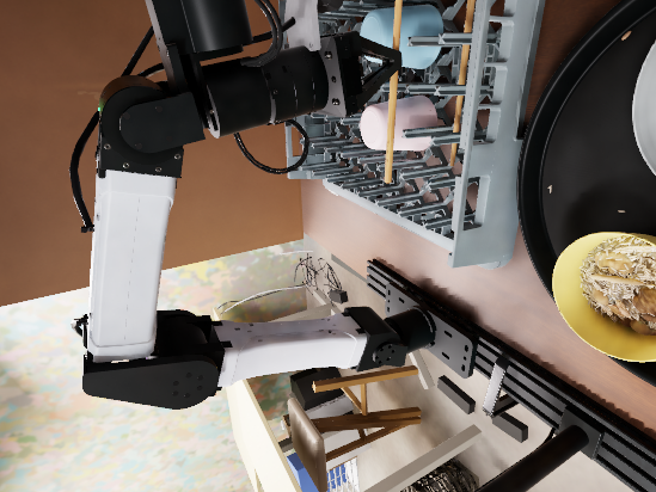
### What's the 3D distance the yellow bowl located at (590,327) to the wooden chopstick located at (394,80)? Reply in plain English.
Roughly 321 mm.

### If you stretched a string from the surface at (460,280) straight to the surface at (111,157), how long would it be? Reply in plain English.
It's about 485 mm.

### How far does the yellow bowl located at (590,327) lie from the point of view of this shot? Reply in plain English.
Somewhere near 394 mm.

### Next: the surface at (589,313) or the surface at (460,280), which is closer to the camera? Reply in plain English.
The surface at (589,313) is closest.

